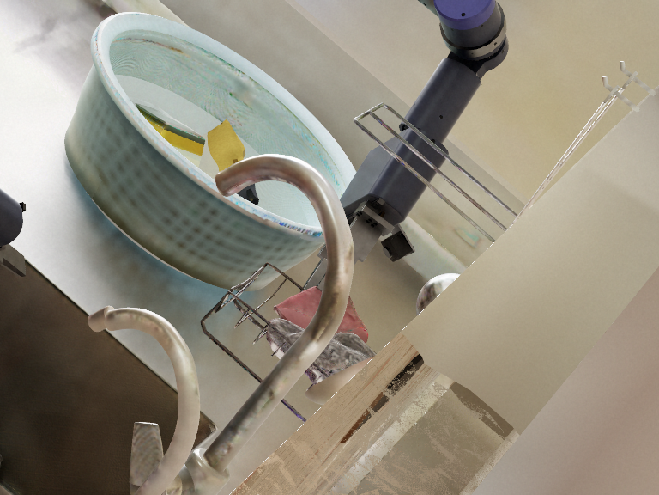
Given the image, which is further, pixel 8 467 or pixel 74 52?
pixel 74 52

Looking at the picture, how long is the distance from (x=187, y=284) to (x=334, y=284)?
644 millimetres

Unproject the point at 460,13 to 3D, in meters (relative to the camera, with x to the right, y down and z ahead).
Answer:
(0.129, -0.231, 3.249)

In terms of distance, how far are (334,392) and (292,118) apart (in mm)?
939

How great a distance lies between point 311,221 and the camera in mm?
3643

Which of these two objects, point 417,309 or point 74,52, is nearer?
point 417,309

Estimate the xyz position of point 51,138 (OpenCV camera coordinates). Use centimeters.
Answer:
(-30.1, -11.8, 356.2)

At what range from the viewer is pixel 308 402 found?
3.458m

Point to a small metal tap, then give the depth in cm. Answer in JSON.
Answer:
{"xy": [184, 357], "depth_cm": 266.3}

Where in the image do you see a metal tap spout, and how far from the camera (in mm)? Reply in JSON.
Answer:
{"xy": [202, 469], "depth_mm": 2927}

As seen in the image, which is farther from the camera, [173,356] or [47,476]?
[47,476]

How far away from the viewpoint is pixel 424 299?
2.718 m

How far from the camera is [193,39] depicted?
144.53 inches

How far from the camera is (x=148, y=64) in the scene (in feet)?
12.003

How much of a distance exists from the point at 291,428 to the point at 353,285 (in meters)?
0.418

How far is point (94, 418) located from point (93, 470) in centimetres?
5.4

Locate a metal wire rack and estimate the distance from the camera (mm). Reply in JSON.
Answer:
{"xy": [380, 143], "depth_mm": 3057}

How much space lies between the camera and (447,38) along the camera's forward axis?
3299 mm

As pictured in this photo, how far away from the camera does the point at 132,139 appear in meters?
3.424

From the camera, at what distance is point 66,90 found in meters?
3.685
